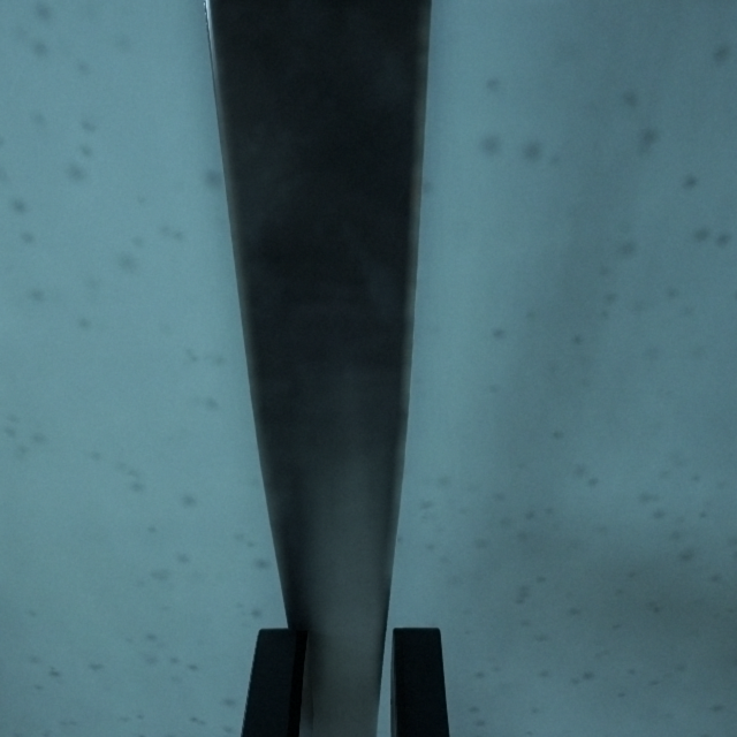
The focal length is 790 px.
- Calculate the distance from point column 417, row 16 to point column 355, row 236.
[A] 0.020 m
[B] 0.073 m
[C] 0.139 m
[D] 0.038 m
- A
- ok so point column 355, row 236 and point column 483, row 215, which one is further away from the camera in this shot
[A] point column 355, row 236
[B] point column 483, row 215
- B
- depth from camera for point column 212, row 192
[A] 0.160 m
[B] 0.101 m
- B
- Which lies at the greater depth: point column 306, row 168 or point column 465, row 676?
[A] point column 465, row 676
[B] point column 306, row 168
- A
- Give me the direct distance from point column 483, row 215 to point column 465, row 676.
[A] 0.036 m
[B] 0.059 m
[C] 0.098 m
[D] 0.162 m
- C
- Quick one: point column 417, row 16 nearer the lens than point column 499, row 350?
[A] Yes
[B] No
- A
